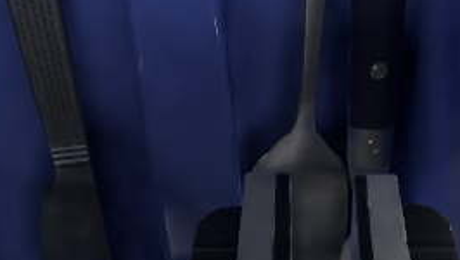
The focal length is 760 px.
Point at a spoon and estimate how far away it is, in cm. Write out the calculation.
Position in the image: (367, 45)
Opposite edges: (349, 48), (401, 51)
Apparent size = sqrt((401 - 349)**2 + (51 - 48)**2) = 52 px
Real size ~ 1.2 cm
Distance = focal length * real size / apparent size = 760 * 1.2 / 52 = 17.5 cm
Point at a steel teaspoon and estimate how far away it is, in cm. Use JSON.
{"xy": [322, 243], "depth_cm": 20.5}
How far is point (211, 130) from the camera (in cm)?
18.7
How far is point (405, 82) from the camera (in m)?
0.195
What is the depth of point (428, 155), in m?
0.192
